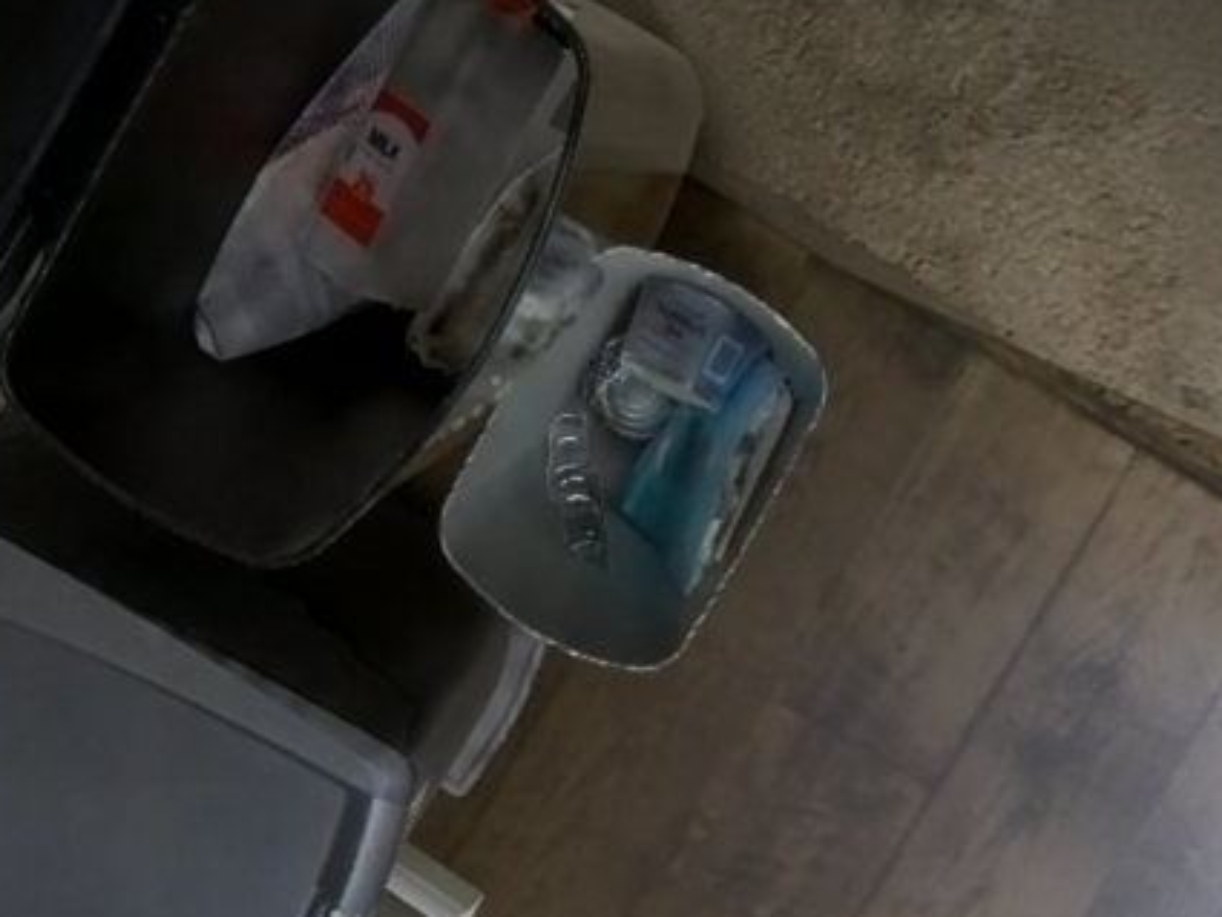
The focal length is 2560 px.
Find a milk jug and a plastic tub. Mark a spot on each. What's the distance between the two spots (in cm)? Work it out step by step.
Milk jug: at (432, 104), depth ≈ 180.7 cm
Plastic tub: at (685, 360), depth ≈ 194.9 cm
Difference across the image ≈ 25.9 cm
Depth difference = 194.9 - 180.7 = 14.2 cm
Straight-line distance = sqrt(difference across the image^2 + depth difference^2) = sqrt(25.9^2 + 14.2^2) = 29.5 cm
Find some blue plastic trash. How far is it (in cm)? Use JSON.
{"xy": [691, 518], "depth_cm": 196.8}
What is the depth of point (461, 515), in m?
1.825
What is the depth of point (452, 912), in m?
2.026
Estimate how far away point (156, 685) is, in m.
1.480
